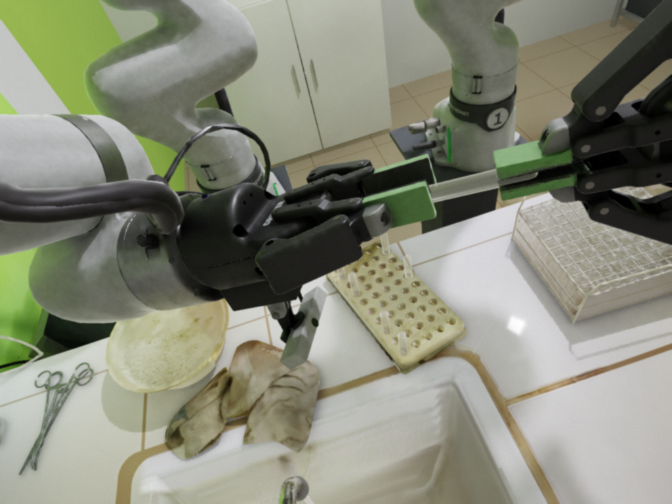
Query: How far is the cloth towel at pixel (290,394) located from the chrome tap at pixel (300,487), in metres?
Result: 0.220 m
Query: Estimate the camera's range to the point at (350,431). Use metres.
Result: 0.582 m
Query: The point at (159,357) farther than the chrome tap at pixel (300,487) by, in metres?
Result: 0.275 m
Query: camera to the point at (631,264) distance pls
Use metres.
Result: 0.559 m
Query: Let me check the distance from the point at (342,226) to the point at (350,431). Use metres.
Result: 0.441 m
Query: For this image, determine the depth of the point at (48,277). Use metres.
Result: 0.340 m
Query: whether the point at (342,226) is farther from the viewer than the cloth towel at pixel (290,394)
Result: no
